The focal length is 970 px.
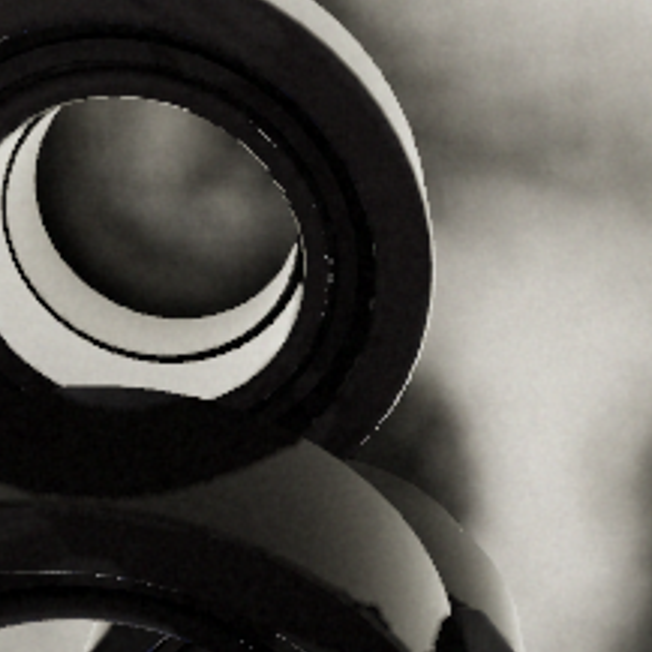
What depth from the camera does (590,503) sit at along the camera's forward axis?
180 mm

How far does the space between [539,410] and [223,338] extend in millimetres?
59

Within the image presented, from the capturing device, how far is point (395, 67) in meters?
0.15

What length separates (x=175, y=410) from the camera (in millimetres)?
93

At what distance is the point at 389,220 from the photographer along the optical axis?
11.3 centimetres

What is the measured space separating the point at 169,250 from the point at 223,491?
83 millimetres

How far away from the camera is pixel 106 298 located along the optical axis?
0.16m

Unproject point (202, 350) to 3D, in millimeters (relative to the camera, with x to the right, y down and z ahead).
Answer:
(-19, 4, 151)

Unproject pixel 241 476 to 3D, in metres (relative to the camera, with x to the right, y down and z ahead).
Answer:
(-0.007, 0.013, 0.087)

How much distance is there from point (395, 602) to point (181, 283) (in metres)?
0.09

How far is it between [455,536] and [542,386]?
0.111 feet

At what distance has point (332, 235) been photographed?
0.394ft

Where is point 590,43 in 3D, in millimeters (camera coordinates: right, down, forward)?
(40, -42, 144)

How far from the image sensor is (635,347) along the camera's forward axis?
0.17m

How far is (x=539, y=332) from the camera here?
0.17 meters

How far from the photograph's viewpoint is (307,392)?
12.8 centimetres
